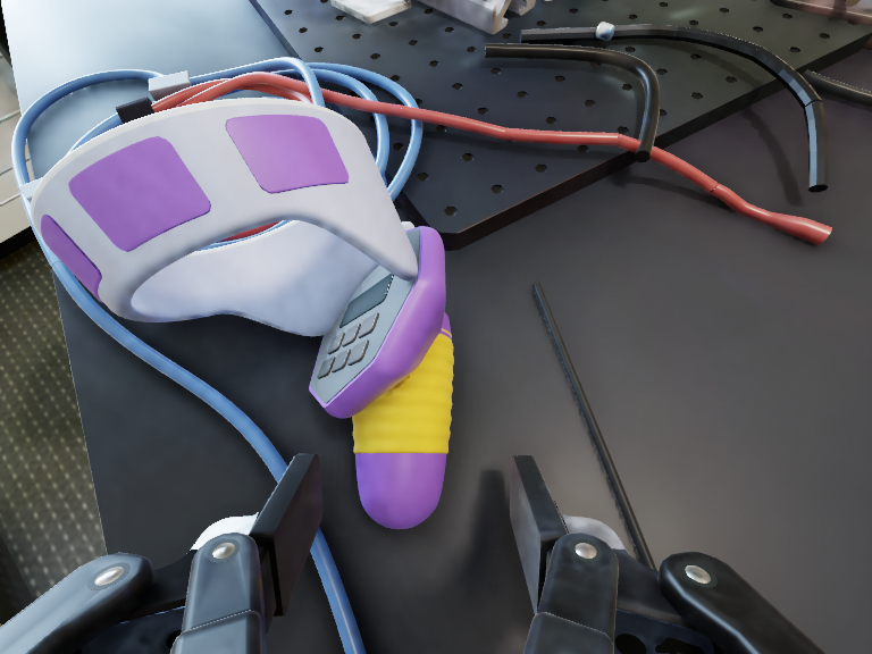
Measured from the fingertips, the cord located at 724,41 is 10.8 in away.
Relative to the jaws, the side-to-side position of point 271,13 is 4.0 in to the left.
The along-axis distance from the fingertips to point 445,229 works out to 2.8 in.
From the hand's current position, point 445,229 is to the right.
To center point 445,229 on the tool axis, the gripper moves 0.4 in to the right and 3.0 in up.
